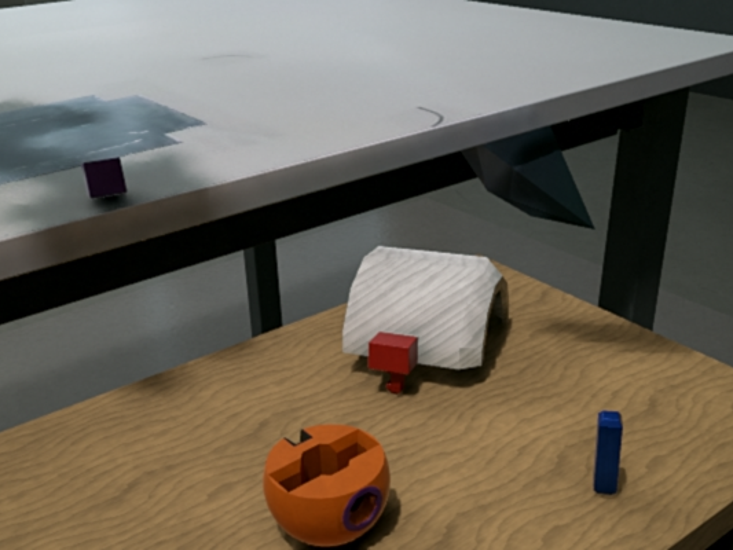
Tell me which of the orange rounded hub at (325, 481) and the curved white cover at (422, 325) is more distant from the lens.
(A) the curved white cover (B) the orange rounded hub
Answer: A
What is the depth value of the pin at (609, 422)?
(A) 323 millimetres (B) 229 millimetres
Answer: A
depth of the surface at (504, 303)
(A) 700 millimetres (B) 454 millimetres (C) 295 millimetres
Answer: B
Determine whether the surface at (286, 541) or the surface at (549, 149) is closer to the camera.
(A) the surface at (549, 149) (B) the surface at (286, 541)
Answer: B
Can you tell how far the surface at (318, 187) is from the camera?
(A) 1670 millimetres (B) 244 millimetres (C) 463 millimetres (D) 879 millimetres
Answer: C
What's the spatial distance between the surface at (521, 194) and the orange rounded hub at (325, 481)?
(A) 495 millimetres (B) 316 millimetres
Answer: B
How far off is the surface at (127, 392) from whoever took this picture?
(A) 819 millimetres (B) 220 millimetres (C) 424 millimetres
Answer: C
